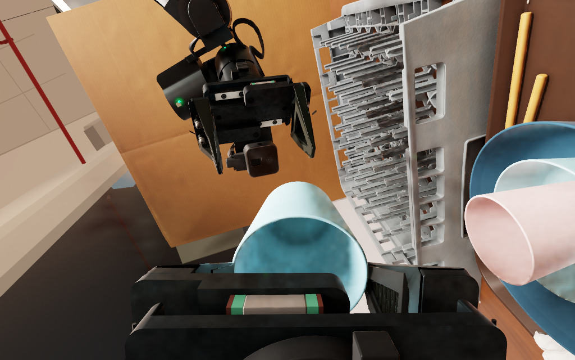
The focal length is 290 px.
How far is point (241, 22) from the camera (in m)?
0.391
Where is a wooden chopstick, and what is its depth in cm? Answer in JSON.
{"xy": [534, 97], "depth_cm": 26.6}
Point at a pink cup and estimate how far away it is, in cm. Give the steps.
Pixel: (524, 219)
Edge pixels: (518, 189), (531, 281)
Apparent size = √((531 - 518)² + (281 - 189)²) = 93 px
Actual size ≈ 7.1 cm
Depth = focal length × actual size / apparent size = 290 × 7.1 / 93 = 22.1 cm
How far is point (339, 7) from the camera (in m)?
0.774
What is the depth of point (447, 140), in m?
0.344
